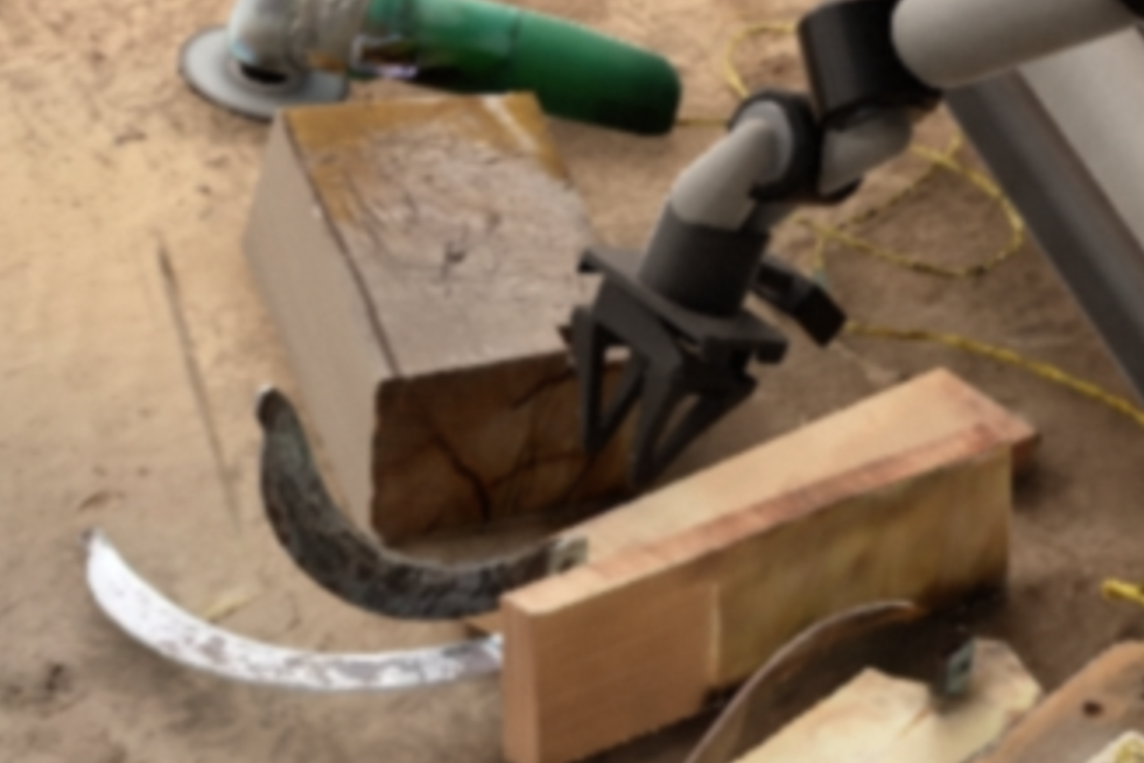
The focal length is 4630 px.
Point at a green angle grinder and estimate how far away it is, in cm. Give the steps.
Position in the image: (344, 8)
Edges: (200, 30), (639, 47)
Size in pixels = sqrt((639 - 200)^2 + (47 - 30)^2) = 439 px
Real size ≈ 27.5 cm
Distance = focal length * real size / size in pixels = 4630 * 27.5 / 439 = 290.0 cm
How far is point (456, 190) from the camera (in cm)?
258.3
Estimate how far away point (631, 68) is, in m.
2.80
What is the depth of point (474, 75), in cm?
279.0
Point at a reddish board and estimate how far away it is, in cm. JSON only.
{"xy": [634, 610], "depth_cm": 231.9}
